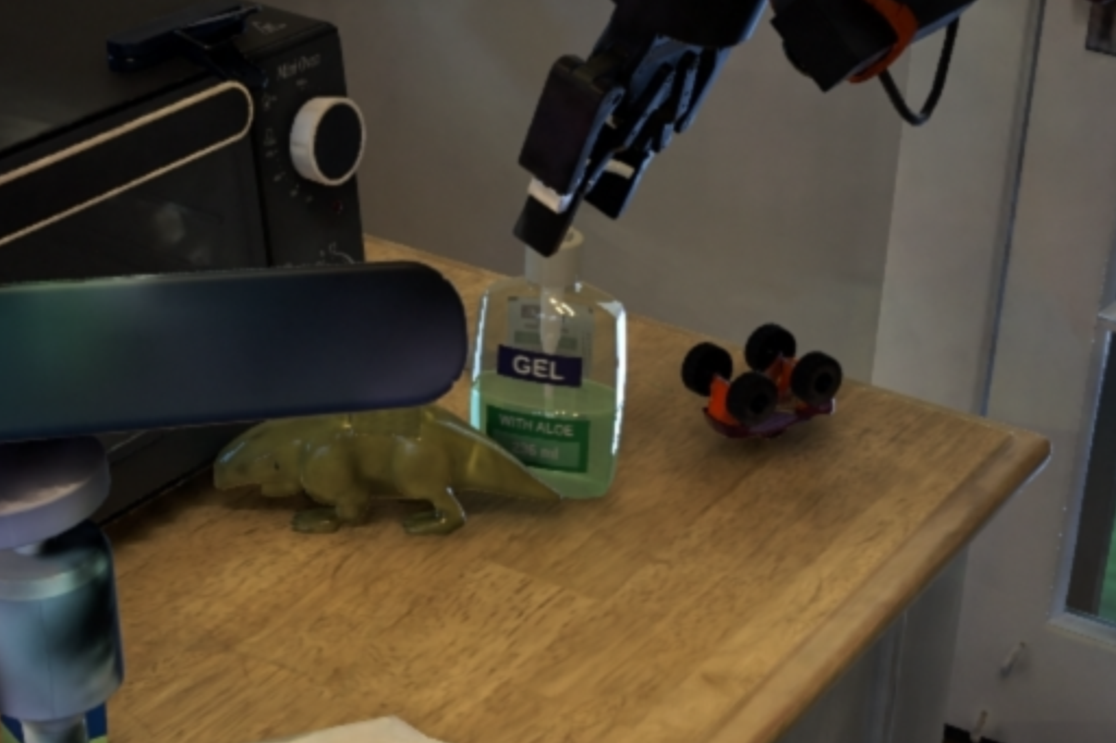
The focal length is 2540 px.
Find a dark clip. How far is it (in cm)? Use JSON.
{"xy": [223, 18], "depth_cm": 114.7}
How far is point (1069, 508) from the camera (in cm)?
251.2
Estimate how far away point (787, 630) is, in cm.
116.3
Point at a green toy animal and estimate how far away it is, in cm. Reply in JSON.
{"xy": [371, 458], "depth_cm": 120.1}
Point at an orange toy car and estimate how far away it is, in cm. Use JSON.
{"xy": [783, 404], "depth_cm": 131.0}
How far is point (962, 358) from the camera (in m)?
2.488
